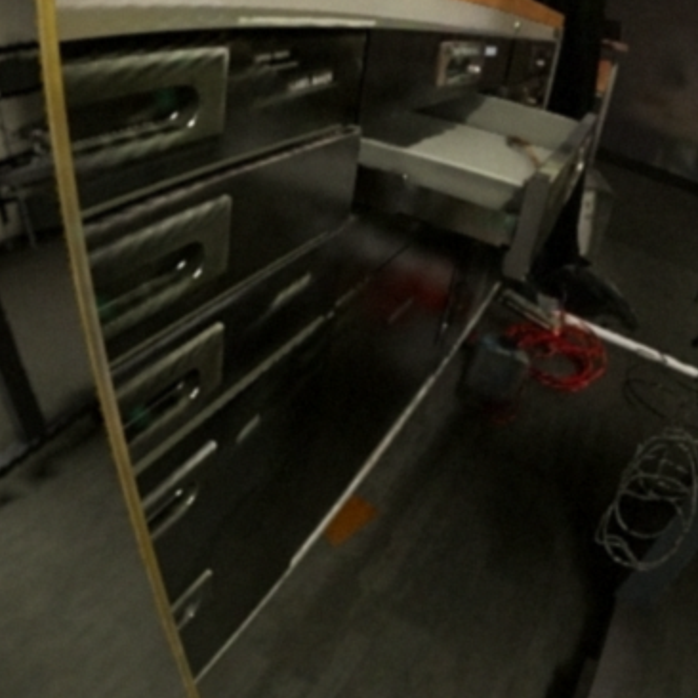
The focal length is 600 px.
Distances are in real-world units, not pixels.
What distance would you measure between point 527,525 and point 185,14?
1.156 metres

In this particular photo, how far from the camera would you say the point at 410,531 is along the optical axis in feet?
3.702

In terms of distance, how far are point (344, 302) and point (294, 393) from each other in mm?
106

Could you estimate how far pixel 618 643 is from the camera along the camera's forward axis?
0.858 metres

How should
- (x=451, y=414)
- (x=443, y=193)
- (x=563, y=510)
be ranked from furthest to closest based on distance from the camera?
(x=451, y=414), (x=563, y=510), (x=443, y=193)

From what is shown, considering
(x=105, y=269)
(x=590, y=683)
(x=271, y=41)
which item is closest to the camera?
(x=105, y=269)

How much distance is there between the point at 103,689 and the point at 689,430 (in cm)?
170.5

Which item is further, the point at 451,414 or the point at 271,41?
the point at 451,414

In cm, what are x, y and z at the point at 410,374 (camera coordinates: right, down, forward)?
(10.8, 4.5, 104.9)

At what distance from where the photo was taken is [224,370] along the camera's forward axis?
16.78 inches

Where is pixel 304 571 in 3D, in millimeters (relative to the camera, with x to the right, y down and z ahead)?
(-73, 392, 1013)

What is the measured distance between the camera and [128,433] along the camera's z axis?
0.351 m

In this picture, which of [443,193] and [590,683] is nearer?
[443,193]

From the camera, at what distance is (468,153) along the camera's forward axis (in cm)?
78.6

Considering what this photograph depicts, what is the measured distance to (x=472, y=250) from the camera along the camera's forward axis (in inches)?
43.93

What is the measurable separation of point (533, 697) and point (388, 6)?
985 millimetres

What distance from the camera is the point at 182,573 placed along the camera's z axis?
0.498 meters

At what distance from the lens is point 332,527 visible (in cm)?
110.7

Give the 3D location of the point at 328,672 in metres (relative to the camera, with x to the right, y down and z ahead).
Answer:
(-0.022, 0.507, 0.855)

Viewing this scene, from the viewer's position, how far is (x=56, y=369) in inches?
6.88

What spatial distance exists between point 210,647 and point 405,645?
39.5cm

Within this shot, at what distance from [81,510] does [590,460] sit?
1.381m

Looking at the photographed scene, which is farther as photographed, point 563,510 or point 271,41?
point 563,510
